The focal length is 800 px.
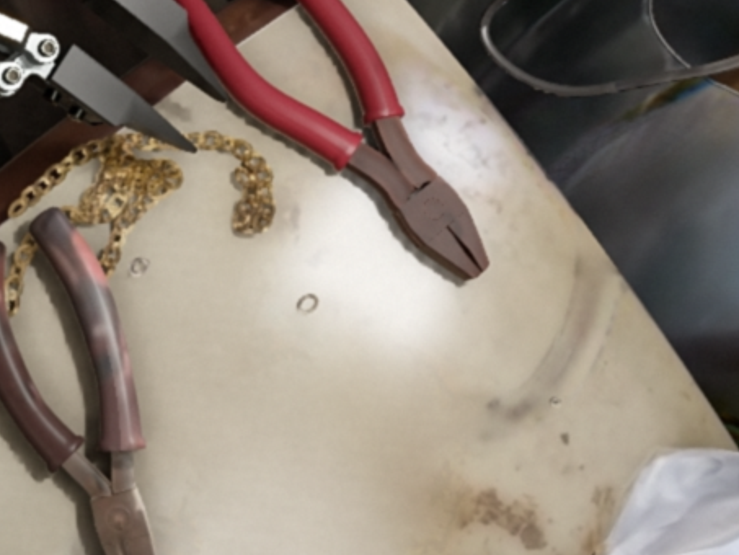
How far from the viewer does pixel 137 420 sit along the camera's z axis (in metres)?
0.257

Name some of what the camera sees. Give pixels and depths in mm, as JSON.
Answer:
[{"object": "red handled pliers", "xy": [434, 219], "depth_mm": 289}]

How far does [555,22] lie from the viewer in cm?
32.9

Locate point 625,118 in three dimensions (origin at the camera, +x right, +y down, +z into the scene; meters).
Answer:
(0.105, -0.066, 0.311)

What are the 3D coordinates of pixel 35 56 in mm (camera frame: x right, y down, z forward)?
(-94, -64, 207)

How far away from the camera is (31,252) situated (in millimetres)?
262

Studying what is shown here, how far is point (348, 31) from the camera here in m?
0.290

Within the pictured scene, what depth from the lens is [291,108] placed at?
28.0cm

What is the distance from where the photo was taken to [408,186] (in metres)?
0.289

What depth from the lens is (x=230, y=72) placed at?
27.7cm

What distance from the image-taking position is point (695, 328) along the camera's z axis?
381 mm
